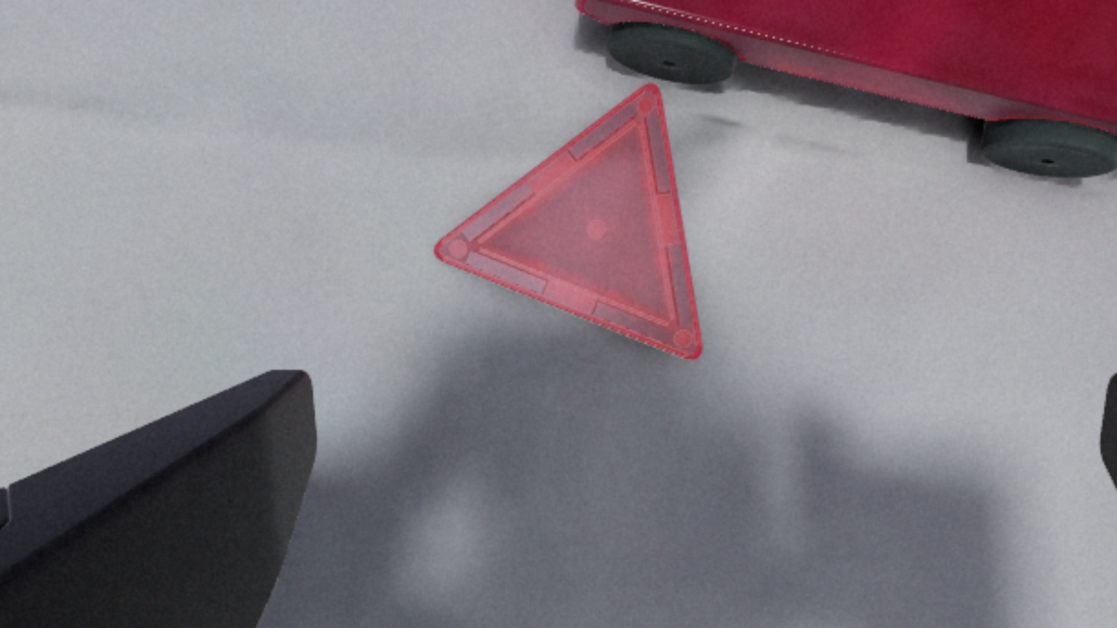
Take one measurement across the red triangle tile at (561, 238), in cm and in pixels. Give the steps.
Physical size: about 6.3 cm
Edges: (437, 259), (682, 219)
Size in the image = sqrt((682 - 437)^2 + (259 - 219)^2) = 248 px
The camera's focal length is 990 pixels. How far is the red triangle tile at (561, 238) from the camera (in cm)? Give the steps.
Distance = focal length * physical size / size in the image = 990 * 6.3 / 248 = 25.1 cm
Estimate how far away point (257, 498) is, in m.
0.09
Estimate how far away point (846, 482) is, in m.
0.25
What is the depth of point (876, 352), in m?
0.26
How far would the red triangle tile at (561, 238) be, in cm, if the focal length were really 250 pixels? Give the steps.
Distance = focal length * physical size / size in the image = 250 * 6.3 / 248 = 6.4 cm
